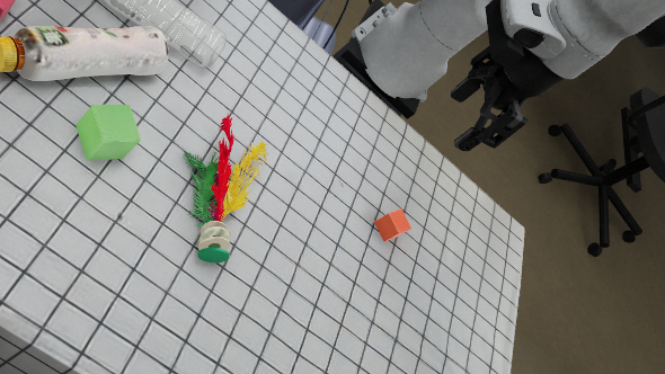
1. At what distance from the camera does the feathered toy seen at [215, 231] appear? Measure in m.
The camera is 0.898 meters from the feathered toy seen at [215, 231].
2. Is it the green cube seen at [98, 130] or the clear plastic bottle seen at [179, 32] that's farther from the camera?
The clear plastic bottle.
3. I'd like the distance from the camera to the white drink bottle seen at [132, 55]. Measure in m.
The white drink bottle seen at [132, 55] sits about 0.908 meters away.
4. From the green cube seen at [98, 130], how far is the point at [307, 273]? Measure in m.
Roughly 0.344 meters in a straight line.
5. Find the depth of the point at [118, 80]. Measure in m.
Somewhere near 0.945 meters.
